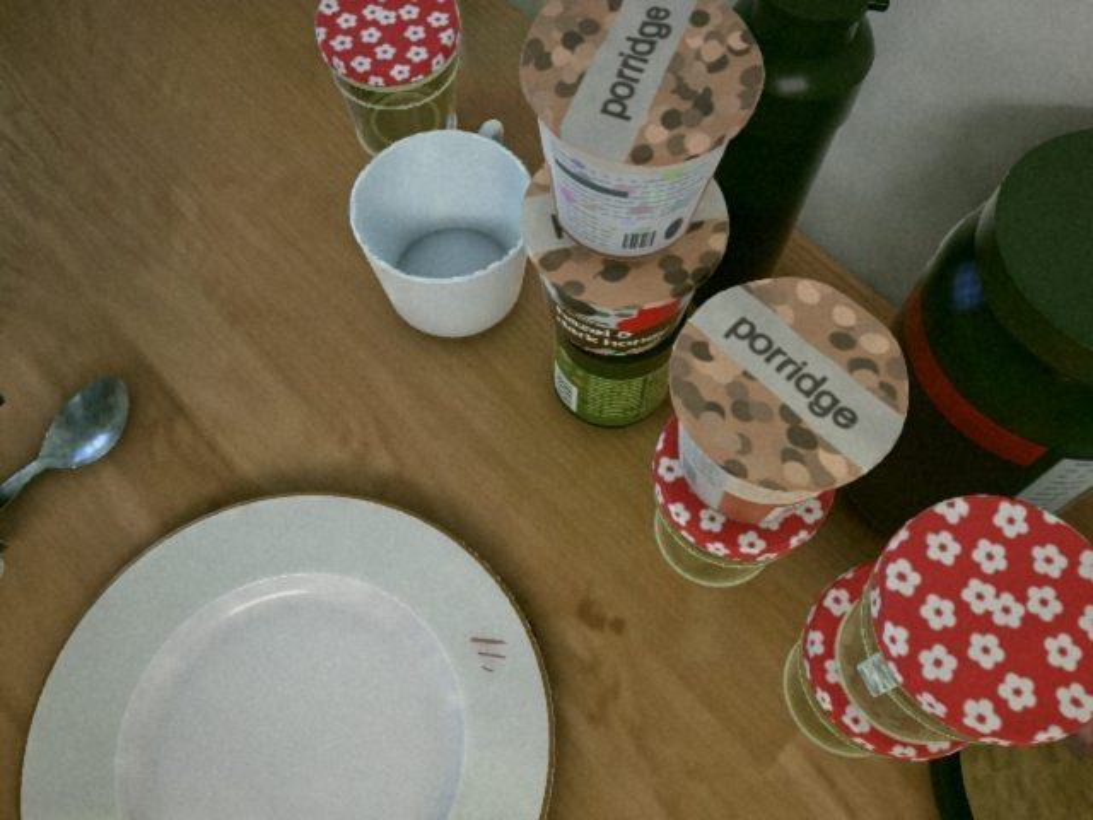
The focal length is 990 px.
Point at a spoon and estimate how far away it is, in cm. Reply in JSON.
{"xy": [101, 412], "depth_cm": 54.8}
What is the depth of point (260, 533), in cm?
50.5
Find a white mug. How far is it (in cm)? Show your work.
Location: (412, 192)
Opposite edges: (408, 136), (500, 320)
Size in pixels = √((500 − 408)² + (320 − 136)²) = 206 px
True size ≈ 11.2 cm
Depth = focal length × true size ÷ size in pixels = 990 × 11.2 ÷ 206 = 53.8 cm
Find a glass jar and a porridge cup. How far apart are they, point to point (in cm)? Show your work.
Glass jar: pixel (958, 629), depth ≈ 32.0 cm
Porridge cup: pixel (636, 296), depth ≈ 41.8 cm
Gap across the image ≈ 15.3 cm
Depth gap = 41.8 − 32.0 = 9.8 cm
Distance = √(gap across the image² + depth gap²) = √(15.3² + 9.8²) = 18.2 cm
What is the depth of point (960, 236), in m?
0.400
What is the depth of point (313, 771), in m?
0.471
